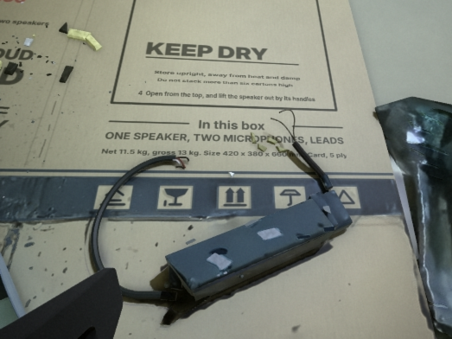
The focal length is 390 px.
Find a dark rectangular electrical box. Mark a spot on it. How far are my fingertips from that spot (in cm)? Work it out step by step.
Where the fingertips would meet: pixel (295, 286), depth ≈ 10.7 cm
Dark rectangular electrical box: pixel (313, 223), depth ≈ 49.6 cm
Ahead = object depth − fingertip depth = 49.6 − 10.7 = 38.9 cm
Right of the fingertips ≈ 4.2 cm
Down from the fingertips ≈ 7.5 cm
Distance = √(ahead² + right² + down²) = √(38.9² + 4.2² + 7.5²) = 39.8 cm
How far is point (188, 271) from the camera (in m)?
0.444
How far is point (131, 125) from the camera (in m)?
0.592
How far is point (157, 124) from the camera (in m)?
0.599
